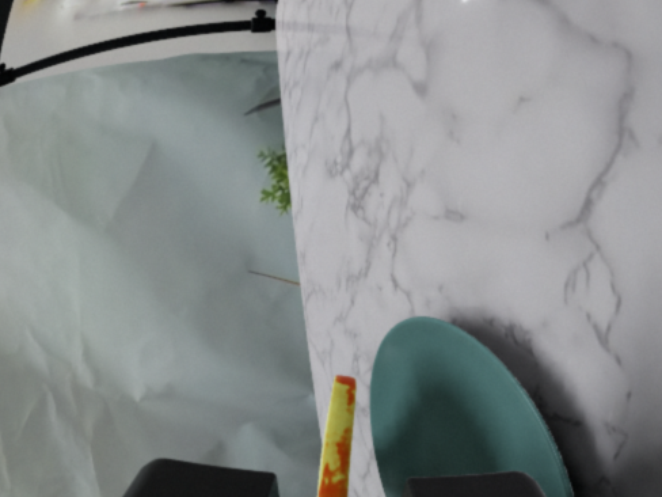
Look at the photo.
the surface at (465, 322) depth from viewpoint (inches): 6.5
depth to the surface at (651, 463) (inches): 2.7
lens-to-yellow toast slice seen at (342, 408) distance (inches): 5.4
depth difference (the surface at (398, 217) farther than the surface at (527, 212)) (inches): 3.9
